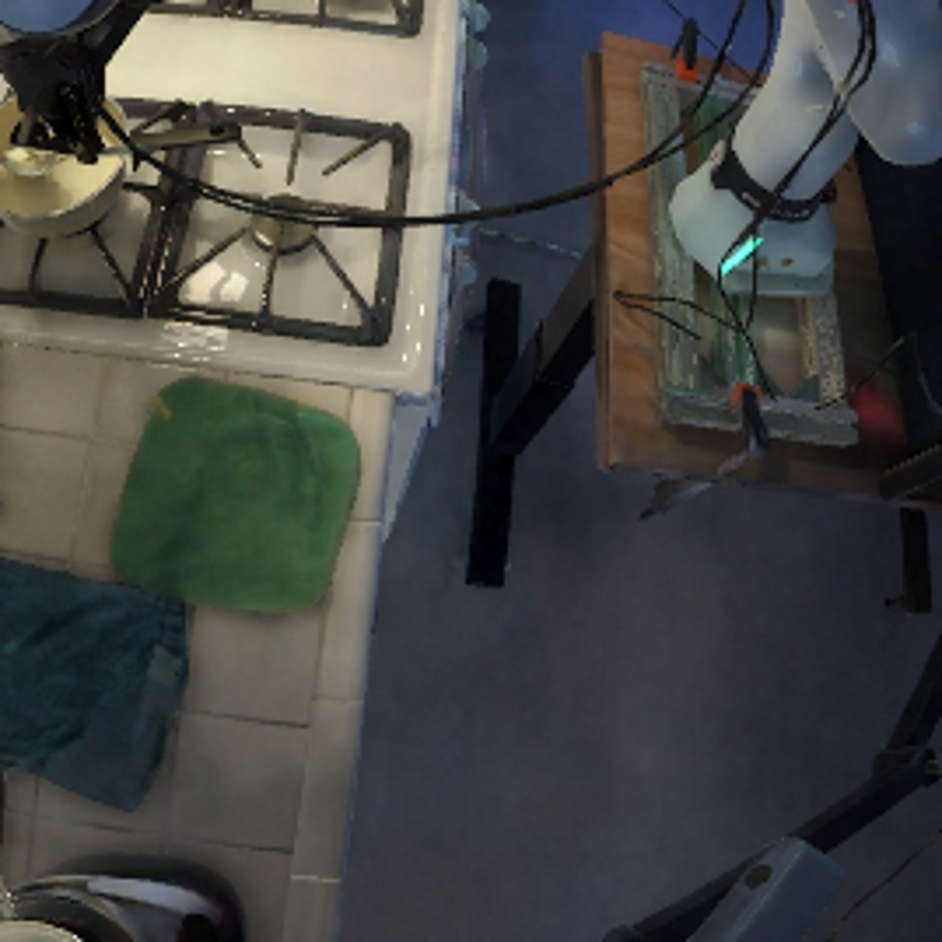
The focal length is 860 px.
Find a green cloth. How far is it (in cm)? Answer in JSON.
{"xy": [232, 463], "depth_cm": 73.6}
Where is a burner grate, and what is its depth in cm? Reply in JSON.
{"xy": [400, 26], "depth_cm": 93.5}
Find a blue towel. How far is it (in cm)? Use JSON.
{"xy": [22, 674], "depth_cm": 65.4}
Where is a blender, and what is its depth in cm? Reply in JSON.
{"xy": [190, 926], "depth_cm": 53.6}
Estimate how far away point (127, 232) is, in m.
0.85
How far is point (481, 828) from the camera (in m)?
1.49
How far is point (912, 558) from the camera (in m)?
1.65
